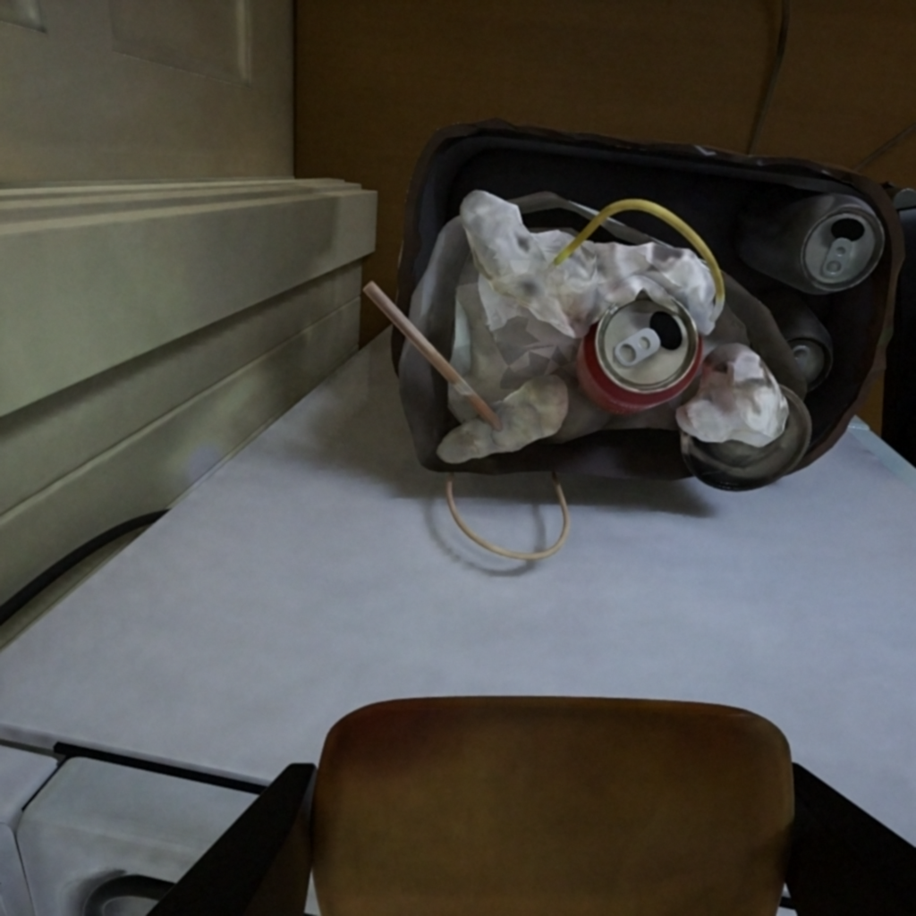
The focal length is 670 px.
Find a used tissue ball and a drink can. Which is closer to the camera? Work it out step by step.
Used tissue ball: at (733, 392), depth: about 38.7 cm
Drink can: at (818, 232), depth: about 44.2 cm
Compare the depths: 38.7 < 44.2
Answer: used tissue ball
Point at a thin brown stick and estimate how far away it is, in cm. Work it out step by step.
Location: (478, 402)
Opposite edges: (366, 284), (501, 430)
Span in the image = sqrt((501 - 366)^2 + (430 - 284)^2) = 199 px
True span: about 11.7 cm
Depth = focal length * true span / span in the image = 670 * 11.7 / 199 = 39.4 cm
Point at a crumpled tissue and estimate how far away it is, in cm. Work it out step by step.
Location: (543, 407)
Opposite edges: (448, 462), (567, 391)
Span in the image = sqrt((567 - 448)^2 + (462 - 391)^2) = 139 px
True span: about 8.5 cm
Depth = focal length * true span / span in the image = 670 * 8.5 / 139 = 41.0 cm
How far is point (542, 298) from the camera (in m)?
0.343
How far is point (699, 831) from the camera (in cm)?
9.3
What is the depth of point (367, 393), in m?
0.657
